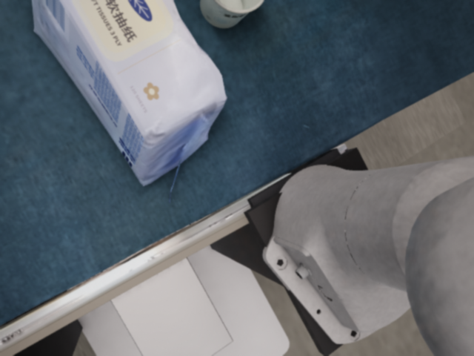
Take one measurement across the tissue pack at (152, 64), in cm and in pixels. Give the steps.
True span ~ 13.6 cm
Opposite edges: (91, 108), (193, 36)
Span in the image = sqrt((193 - 91)**2 + (108 - 36)**2) = 125 px
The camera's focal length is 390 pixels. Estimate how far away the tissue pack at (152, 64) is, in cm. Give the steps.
Depth = focal length * true span / span in the image = 390 * 13.6 / 125 = 42.4 cm
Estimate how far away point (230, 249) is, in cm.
79.0
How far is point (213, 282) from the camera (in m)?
1.031
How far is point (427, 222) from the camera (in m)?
0.164
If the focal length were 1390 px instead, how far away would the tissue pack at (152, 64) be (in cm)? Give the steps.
Depth = focal length * true span / span in the image = 1390 * 13.6 / 125 = 151.2 cm
